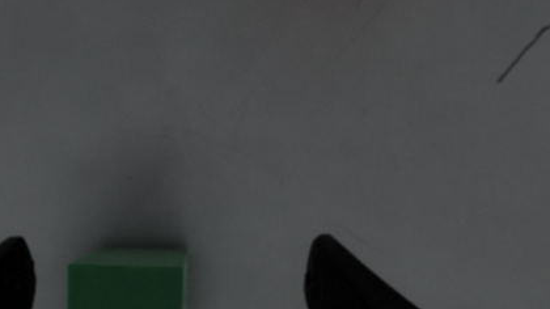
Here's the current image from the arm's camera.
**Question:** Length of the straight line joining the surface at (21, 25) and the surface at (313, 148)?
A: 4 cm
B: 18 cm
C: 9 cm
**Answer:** B: 18 cm

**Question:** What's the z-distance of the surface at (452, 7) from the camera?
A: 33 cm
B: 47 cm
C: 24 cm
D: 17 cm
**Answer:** C: 24 cm

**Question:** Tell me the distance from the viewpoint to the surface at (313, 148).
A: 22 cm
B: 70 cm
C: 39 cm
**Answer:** A: 22 cm

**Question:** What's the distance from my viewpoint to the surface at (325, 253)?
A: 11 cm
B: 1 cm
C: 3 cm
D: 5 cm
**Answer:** A: 11 cm

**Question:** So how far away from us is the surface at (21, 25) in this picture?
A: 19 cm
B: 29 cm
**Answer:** A: 19 cm

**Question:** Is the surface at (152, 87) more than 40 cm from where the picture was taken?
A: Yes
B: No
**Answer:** B: No

